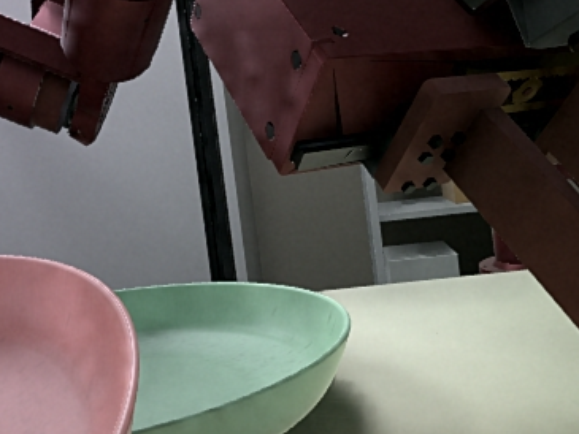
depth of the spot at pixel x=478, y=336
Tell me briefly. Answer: Maybe 31.5 cm.
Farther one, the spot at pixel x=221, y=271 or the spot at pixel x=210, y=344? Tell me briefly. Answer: The spot at pixel x=221, y=271.
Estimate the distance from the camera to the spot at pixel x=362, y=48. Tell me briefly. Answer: Approximately 18.0 cm.
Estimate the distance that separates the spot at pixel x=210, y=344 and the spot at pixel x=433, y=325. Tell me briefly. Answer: Straight line: 10.4 cm.
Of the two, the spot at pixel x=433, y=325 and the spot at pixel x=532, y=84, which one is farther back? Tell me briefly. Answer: The spot at pixel x=433, y=325 is the farther one.
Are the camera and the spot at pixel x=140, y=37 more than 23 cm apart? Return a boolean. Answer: true
